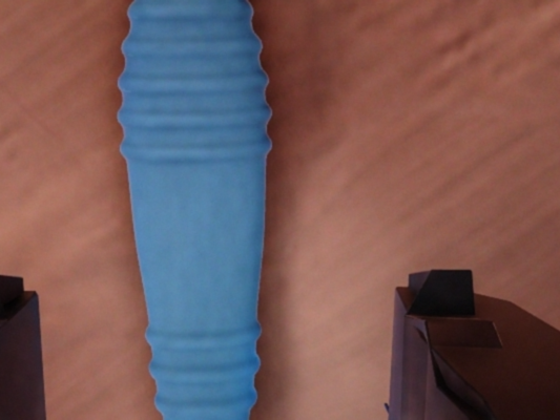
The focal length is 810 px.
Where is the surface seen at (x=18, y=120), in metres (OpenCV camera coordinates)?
(-0.044, -0.015, 0.135)

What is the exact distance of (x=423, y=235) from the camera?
0.468 ft

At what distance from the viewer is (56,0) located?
131 mm

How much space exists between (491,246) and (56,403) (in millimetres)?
83

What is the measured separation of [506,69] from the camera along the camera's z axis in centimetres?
13.6

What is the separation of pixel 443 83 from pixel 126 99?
0.174ft

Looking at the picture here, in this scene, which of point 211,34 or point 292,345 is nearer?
point 211,34

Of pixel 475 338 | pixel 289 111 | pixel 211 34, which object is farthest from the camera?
pixel 289 111

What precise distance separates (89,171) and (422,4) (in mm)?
62

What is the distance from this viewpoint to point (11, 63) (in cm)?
13.3

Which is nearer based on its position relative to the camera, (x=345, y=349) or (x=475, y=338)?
(x=475, y=338)

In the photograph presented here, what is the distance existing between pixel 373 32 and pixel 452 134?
0.073 ft

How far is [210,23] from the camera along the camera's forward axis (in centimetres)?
11.5

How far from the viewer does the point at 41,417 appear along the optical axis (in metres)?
0.089

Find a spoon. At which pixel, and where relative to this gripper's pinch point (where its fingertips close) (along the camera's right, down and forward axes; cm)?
(199,196), offset (-0.6, -2.3, 3.6)

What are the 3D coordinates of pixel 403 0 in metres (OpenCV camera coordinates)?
(0.020, -0.034, 0.133)

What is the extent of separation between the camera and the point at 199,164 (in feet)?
0.409

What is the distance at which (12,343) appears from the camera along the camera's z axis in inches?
3.09
